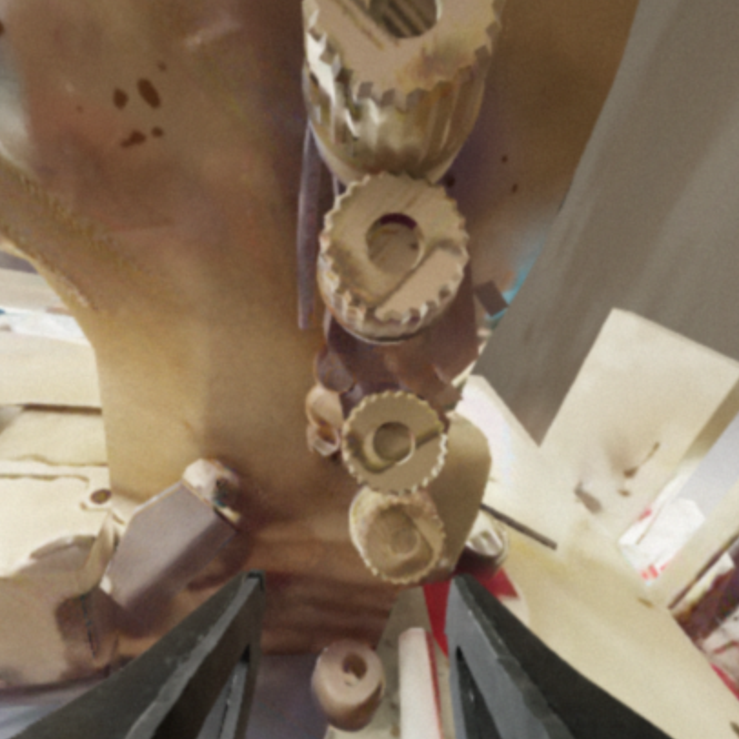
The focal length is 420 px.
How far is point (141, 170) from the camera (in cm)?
10.3
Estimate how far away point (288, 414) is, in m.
0.16
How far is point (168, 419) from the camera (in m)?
0.15
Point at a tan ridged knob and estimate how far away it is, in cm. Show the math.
Pixel: (412, 546)
Opposite edges: (351, 535), (443, 535)
Size in the image = 443 - 351 = 92 px
True size ≈ 2.9 cm
Distance from the camera = focal length * true size / size in the image = 420 * 2.9 / 92 = 13.2 cm
